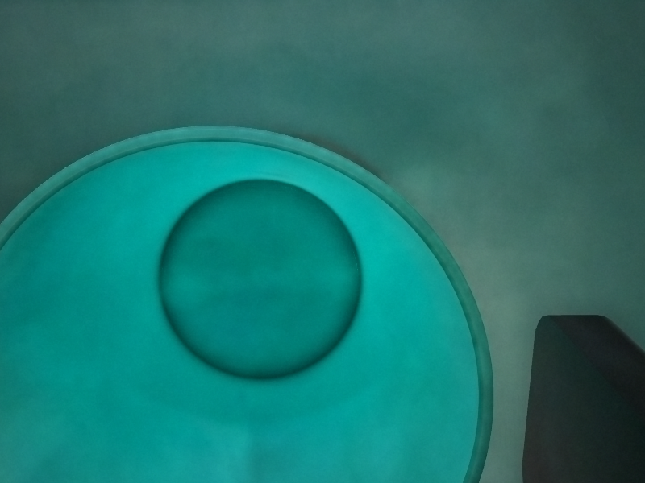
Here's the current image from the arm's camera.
Prompt: lateral/vertical alignment correction for the point at 266,245
I need it in inches.
Response: right by 0.1 / up by 0.1

Prompt: The point at 530,226 sideways from the fingers: how far (inches)?
Response: right by 1.8

Prompt: How far must the end effector move forward until its tips are level with the point at 266,245 (inches)?
Response: 1.8

